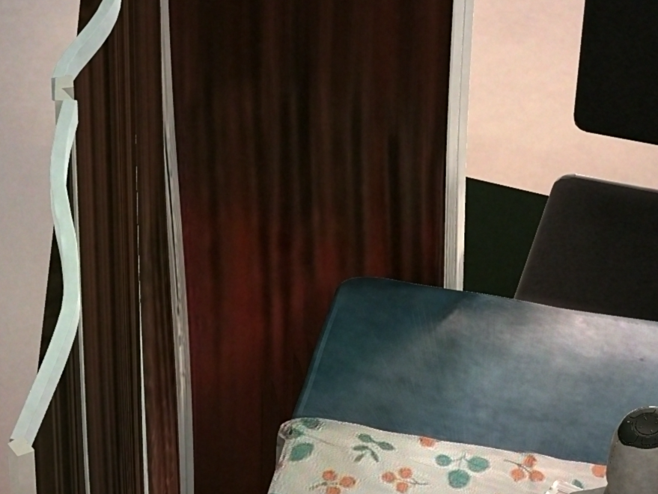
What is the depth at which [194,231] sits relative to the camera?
4530mm

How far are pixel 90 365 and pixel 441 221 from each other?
3.656 ft

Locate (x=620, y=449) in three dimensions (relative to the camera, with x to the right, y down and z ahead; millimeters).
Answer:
(349, 243, 3668)

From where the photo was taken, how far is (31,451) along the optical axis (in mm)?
2730

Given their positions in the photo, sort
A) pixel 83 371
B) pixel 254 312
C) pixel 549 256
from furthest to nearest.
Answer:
1. pixel 549 256
2. pixel 254 312
3. pixel 83 371

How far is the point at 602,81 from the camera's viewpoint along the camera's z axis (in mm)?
4978

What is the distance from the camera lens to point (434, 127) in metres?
4.40

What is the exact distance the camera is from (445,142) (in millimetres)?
4417

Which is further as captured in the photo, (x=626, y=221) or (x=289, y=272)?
(x=626, y=221)

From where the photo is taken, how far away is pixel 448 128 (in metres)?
4.40

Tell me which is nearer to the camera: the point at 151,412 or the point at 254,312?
the point at 151,412

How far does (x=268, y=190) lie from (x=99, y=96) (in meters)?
1.18

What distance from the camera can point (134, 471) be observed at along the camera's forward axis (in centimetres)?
386.3

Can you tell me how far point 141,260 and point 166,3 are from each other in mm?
387

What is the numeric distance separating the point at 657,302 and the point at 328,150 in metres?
0.71

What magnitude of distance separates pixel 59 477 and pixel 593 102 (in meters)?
2.23

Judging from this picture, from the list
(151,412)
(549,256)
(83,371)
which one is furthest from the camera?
(549,256)

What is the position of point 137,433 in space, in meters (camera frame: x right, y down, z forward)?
(-0.242, 0.235, 3.861)

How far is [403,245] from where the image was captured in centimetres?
451.9

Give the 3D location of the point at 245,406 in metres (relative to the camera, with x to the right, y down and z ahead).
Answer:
(-0.129, 0.246, 4.727)

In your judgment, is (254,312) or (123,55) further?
(254,312)

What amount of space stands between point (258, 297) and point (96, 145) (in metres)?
1.28

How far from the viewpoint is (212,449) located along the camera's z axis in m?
4.80
